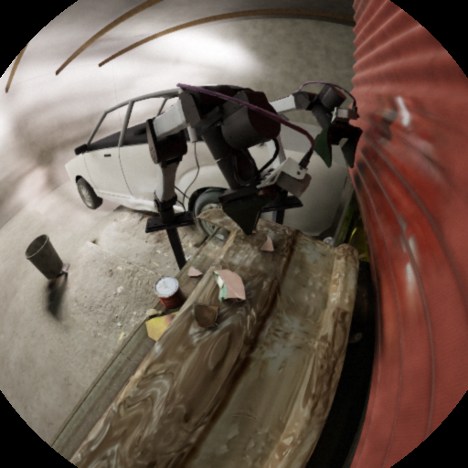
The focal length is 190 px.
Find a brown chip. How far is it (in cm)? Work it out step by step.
Pixel: (205, 315)
Edge pixels: (193, 315), (217, 315)
Size in the image = 217 - 193 = 24 px
True size ≈ 3.4 cm
Depth = focal length * true size / size in the image = 190 * 3.4 / 24 = 26.9 cm
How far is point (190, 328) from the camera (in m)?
0.255
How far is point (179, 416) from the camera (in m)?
0.156
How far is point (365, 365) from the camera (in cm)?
33.7
